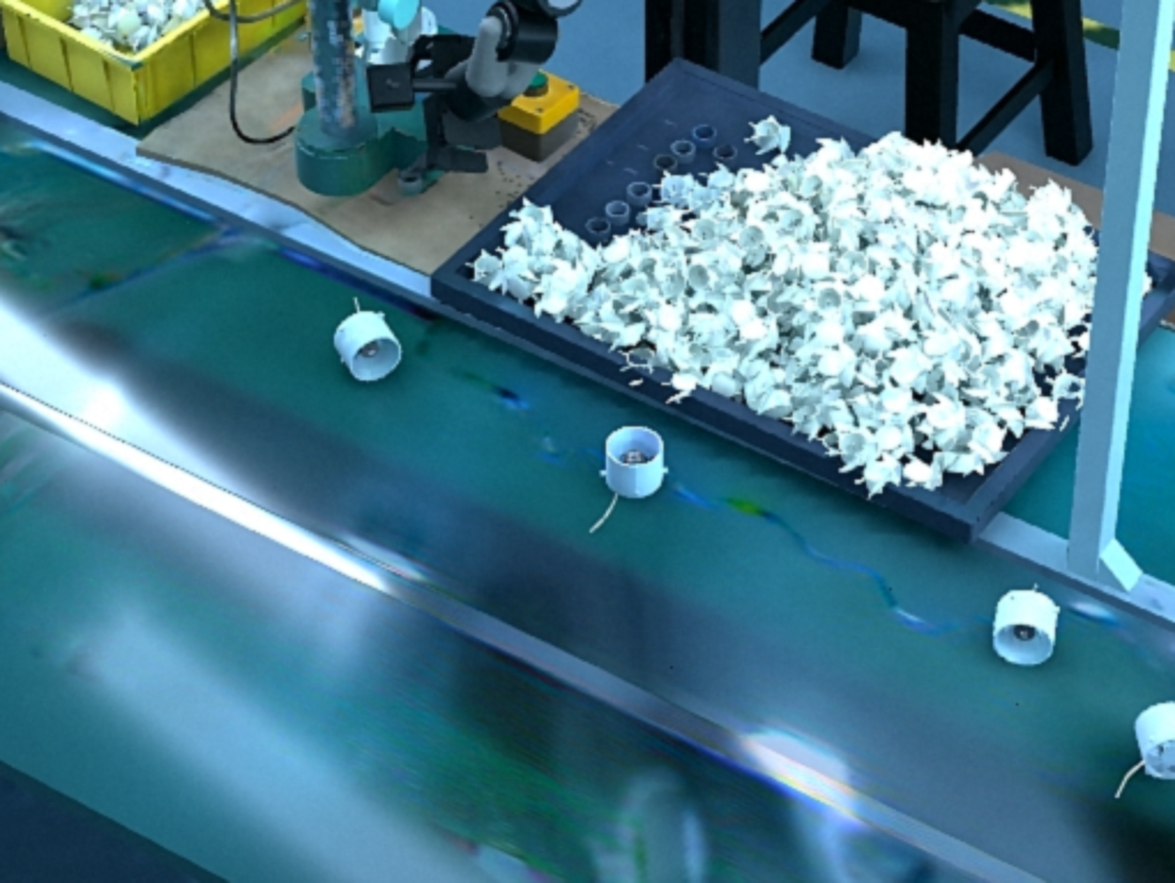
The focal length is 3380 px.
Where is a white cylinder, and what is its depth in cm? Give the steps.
Position in the image: (1164, 736)
Endpoints: (1143, 712), (1162, 779)
Size in the image = sqrt((1162 - 1143)**2 + (779 - 712)**2) = 70 px
Actual size ~ 5.7 cm
Depth = focal length * actual size / size in the image = 3380 * 5.7 / 70 = 275.2 cm
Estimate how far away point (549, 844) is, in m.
2.693
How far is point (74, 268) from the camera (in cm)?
323.0
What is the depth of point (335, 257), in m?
3.226
